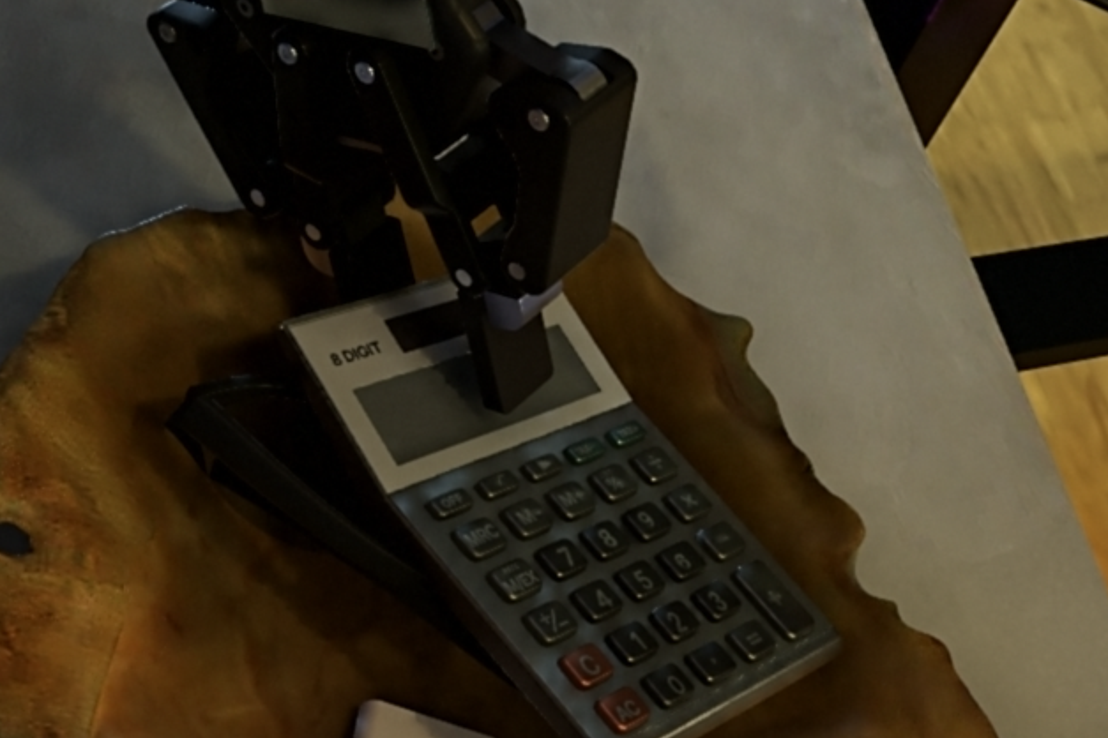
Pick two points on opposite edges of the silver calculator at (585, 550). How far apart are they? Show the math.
Real size ≈ 14.1 cm
Edge pixels: (377, 295), (725, 721)
Size in the image = sqrt((725 - 377)^2 + (721 - 295)^2) = 550 px
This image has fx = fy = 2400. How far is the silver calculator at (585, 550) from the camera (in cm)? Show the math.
Distance = focal length * real size / size in the image = 2400 * 14.1 / 550 = 61.5 cm
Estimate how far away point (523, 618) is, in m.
0.575
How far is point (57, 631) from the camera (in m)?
0.565
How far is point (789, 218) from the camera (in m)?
0.756
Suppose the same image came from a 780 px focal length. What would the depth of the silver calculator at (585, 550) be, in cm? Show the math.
Distance = focal length * real size / size in the image = 780 * 14.1 / 550 = 20.0 cm
